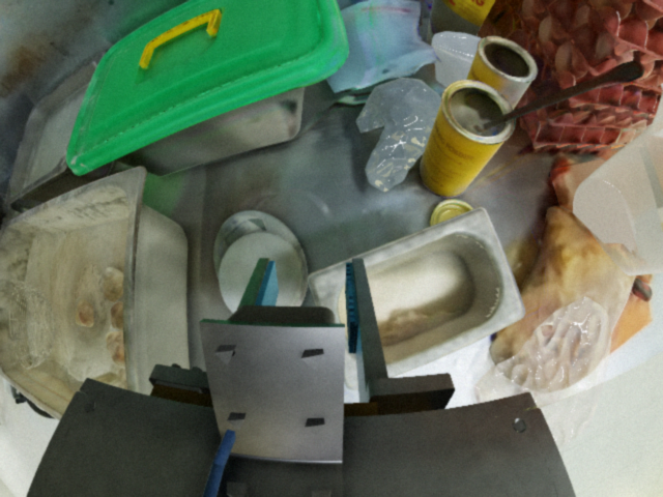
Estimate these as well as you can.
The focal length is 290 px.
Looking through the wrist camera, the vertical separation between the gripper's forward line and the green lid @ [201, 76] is 13 centimeters up.
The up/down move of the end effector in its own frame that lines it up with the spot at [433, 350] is 10 centimeters down.
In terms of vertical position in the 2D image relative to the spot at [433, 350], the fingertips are further up.
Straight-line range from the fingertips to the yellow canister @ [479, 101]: 25 centimeters.
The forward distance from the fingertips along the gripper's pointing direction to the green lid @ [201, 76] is 18 centimeters.
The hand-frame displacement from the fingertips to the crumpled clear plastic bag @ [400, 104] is 9 centimeters to the right, 9 centimeters up and 21 centimeters forward.
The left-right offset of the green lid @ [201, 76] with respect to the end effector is 13 centimeters to the left.
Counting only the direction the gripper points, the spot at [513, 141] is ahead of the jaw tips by 25 centimeters.
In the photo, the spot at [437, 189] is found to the right of the gripper.
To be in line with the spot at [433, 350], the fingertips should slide 10 centimeters to the right.
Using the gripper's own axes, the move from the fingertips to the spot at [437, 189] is 14 centimeters to the right, 1 centimeter down and 19 centimeters forward.
